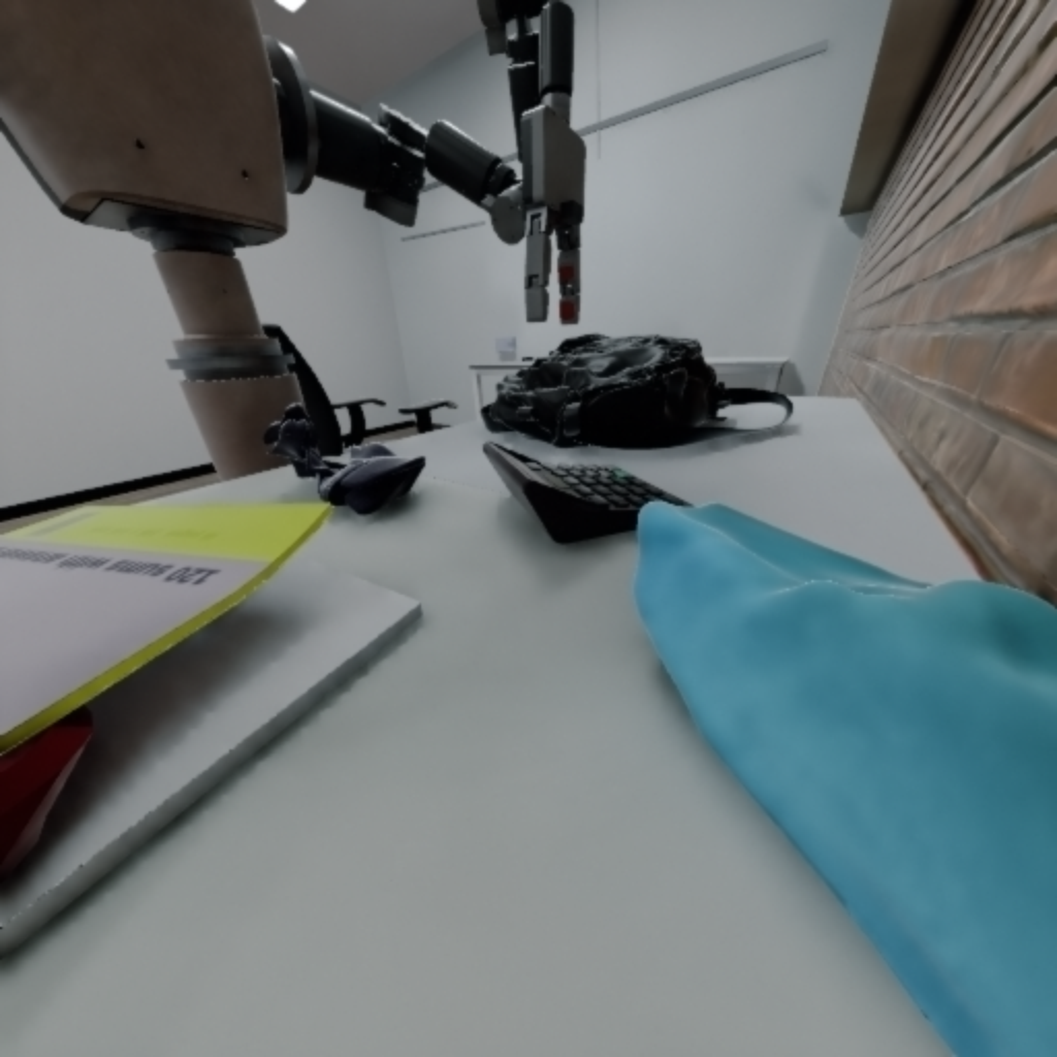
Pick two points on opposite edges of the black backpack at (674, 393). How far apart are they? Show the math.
Actual size ≈ 45.8 cm
Opposite edges: (495, 387), (788, 397)
Size in the image = √((788 - 495)² + (397 - 387)²) = 293 px
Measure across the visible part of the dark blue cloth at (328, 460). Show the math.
Actual size ≈ 14.7 cm
Opposite edges: (264, 433), (406, 493)
Size in the image = √((406 - 264)² + (493 - 433)²) = 154 px
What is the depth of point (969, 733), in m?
0.067
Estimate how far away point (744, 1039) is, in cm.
7.1
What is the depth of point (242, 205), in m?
0.485
